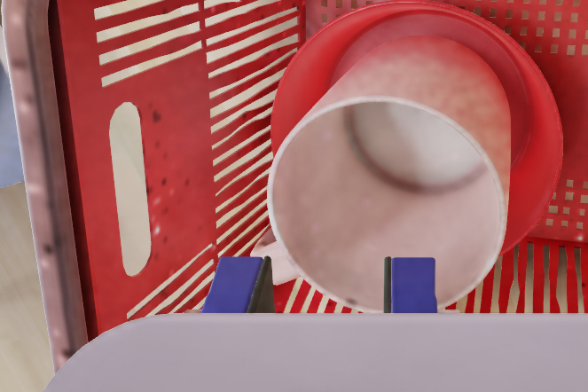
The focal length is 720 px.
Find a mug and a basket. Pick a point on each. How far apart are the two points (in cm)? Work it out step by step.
Mug: pixel (426, 122), depth ~ 32.3 cm
Basket: pixel (46, 20), depth ~ 18.9 cm
Difference in the image plane ~ 11.1 cm
Depth difference = 32.3 - 18.9 = 13.4 cm
Total distance = sqrt(difference in the image plane**2 + depth difference**2) = sqrt(11.1**2 + 13.4**2) = 17.4 cm
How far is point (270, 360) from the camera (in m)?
0.074
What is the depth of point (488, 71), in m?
0.296
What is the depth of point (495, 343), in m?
0.075
